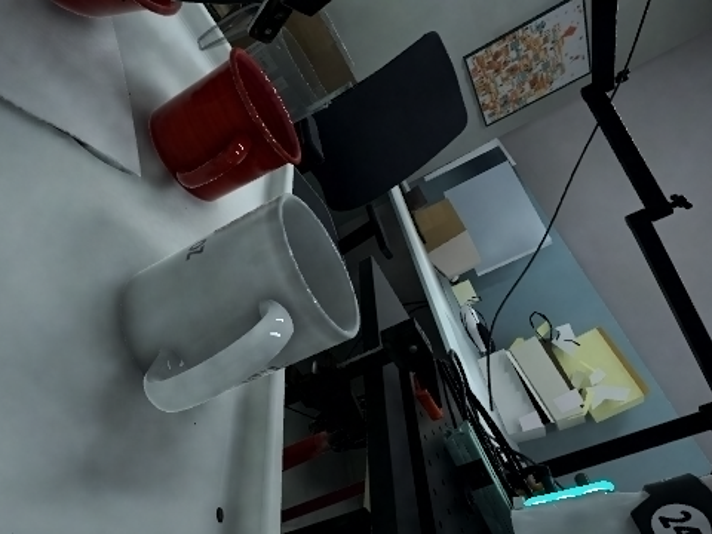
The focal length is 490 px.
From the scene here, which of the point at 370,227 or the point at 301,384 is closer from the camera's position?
the point at 301,384

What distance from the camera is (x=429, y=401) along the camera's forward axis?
0.421 meters

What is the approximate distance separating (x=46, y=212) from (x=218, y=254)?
82mm

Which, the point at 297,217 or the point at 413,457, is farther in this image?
the point at 413,457

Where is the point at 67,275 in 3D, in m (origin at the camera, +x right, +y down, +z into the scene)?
(-0.132, 0.004, 0.218)

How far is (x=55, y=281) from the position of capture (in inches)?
8.29

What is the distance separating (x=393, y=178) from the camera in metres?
1.824

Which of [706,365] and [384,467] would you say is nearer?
[384,467]

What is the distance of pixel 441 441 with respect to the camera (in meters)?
0.449

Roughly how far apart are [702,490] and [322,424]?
35.5 centimetres

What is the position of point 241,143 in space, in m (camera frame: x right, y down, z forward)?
(-0.075, -0.081, 0.317)

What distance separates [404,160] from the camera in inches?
70.78

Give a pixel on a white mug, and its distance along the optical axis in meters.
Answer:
(202, 337), 0.225 meters

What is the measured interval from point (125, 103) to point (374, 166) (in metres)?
1.496

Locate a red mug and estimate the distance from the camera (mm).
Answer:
[244, 125], 325 mm

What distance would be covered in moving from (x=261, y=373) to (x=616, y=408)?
1773mm

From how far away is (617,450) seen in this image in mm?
760

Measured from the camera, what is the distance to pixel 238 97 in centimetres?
32.0

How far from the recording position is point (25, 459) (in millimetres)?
166
